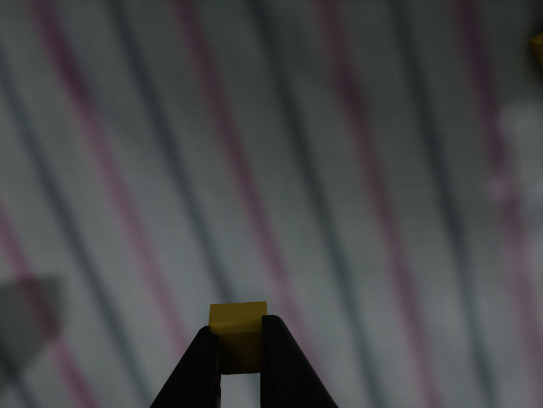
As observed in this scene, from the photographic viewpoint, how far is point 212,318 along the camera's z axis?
0.11 metres

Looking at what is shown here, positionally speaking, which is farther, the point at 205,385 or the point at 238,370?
the point at 238,370

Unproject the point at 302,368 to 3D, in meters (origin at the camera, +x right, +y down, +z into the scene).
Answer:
(0.004, 0.022, 0.090)

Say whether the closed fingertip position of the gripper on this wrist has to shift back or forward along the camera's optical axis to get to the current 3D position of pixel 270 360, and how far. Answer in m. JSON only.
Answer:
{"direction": "back", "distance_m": 0.024}

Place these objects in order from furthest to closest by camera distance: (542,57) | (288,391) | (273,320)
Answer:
(542,57)
(273,320)
(288,391)

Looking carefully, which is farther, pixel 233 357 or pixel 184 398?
pixel 233 357

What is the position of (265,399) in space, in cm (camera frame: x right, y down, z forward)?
(-0.1, 2.8, 9.6)

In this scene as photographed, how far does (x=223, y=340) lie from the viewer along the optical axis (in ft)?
0.36

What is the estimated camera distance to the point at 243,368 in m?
0.11

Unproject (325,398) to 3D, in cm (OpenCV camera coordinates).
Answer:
(0.7, 2.4, 8.2)

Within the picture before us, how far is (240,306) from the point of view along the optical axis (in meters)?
0.12

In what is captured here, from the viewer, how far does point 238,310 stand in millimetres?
113

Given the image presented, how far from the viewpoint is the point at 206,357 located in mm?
99

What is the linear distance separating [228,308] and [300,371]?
0.091ft

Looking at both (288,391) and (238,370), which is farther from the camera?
(238,370)

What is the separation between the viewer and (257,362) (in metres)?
0.11

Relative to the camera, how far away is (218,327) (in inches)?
4.30

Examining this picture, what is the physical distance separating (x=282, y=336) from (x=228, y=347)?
0.040ft

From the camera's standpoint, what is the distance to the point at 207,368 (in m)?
0.10

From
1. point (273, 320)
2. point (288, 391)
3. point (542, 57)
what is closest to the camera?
point (288, 391)

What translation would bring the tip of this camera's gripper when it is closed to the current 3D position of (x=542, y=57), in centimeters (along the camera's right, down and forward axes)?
(6.4, -5.7, 2.8)

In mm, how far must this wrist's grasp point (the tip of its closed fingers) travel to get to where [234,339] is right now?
9
